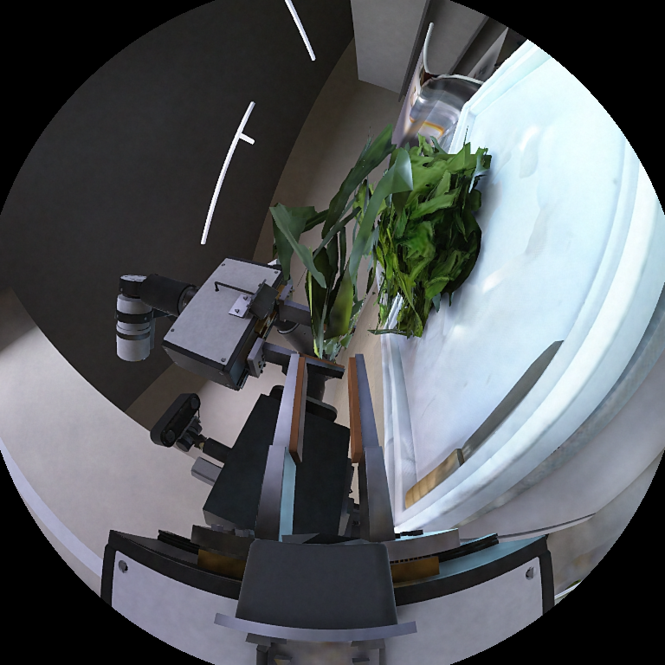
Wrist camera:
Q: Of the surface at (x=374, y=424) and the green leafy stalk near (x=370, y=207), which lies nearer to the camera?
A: the surface at (x=374, y=424)
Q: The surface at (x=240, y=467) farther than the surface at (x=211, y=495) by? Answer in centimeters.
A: ~7.4 centimetres
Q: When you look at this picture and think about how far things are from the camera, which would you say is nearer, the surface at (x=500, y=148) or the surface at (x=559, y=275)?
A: the surface at (x=559, y=275)
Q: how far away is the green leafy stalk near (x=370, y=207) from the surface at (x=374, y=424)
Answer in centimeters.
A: ~11.8 centimetres
